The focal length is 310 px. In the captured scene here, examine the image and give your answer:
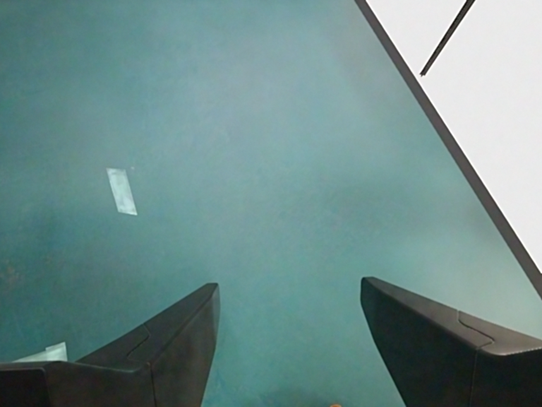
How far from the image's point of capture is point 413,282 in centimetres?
20.6

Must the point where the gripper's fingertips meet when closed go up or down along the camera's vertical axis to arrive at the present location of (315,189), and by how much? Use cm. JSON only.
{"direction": "up", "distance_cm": 4.3}

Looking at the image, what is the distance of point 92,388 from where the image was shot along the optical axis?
3.9cm

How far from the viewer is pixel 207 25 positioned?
0.276 metres

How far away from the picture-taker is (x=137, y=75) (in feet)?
0.852

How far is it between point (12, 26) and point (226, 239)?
0.279m

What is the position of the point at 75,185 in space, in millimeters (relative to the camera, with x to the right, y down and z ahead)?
(-145, -13, 229)

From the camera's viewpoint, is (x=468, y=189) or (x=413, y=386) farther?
(x=468, y=189)

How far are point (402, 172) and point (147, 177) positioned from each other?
191mm

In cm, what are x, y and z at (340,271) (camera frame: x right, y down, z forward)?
(4.7, 4.6, 20.9)

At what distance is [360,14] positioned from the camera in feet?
0.914

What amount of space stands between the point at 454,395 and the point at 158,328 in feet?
0.207

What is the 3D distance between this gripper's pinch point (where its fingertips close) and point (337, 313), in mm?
108

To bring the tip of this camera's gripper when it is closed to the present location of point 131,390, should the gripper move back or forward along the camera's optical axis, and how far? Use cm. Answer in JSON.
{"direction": "back", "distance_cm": 5.9}

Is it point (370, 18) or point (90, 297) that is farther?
point (370, 18)

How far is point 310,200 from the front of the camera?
0.737 ft

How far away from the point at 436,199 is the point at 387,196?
0.115ft

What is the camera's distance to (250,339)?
196 millimetres

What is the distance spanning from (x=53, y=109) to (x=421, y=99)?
0.299 meters

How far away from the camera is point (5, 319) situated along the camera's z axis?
0.201 metres

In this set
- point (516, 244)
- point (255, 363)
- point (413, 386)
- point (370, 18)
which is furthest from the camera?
point (370, 18)

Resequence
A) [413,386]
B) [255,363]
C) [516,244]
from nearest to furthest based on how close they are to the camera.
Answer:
[413,386] → [255,363] → [516,244]

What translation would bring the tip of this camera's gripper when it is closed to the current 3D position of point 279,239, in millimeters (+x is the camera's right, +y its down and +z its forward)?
(-1, -7, 109)

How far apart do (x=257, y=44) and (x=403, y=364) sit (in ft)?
0.869

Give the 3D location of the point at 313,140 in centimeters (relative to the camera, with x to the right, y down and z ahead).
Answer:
(3.3, -4.9, 24.0)

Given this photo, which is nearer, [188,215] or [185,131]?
[188,215]

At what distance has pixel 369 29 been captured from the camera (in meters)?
0.273
